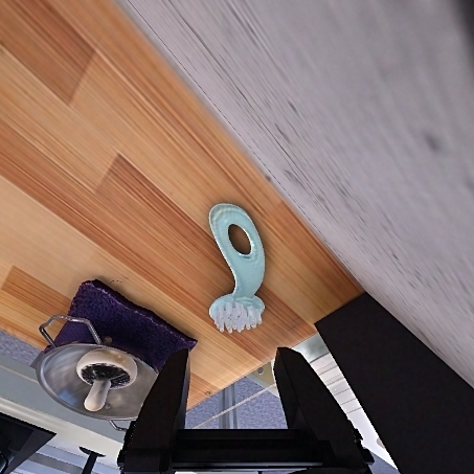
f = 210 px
How deep is the light blue brush at (232, 305) relative to the fingertips, in the gripper's pointing direction (centimeters)? Just the number.
3.7

Report fingertip-to-pixel (168, 348) range. Report lengths in centimeters. Just the number.
8.1

Along the hand's own axes, what displacement gets it to pixel (119, 419) (centimeters)?
left: 9.7, down: 9.9 and forward: 1.9

So is pixel (154, 340) left of the fingers, or right of them?
left

What advance is still needed to bring the fingertips level with pixel (154, 340) (centimeters)? Just the number.
4.6

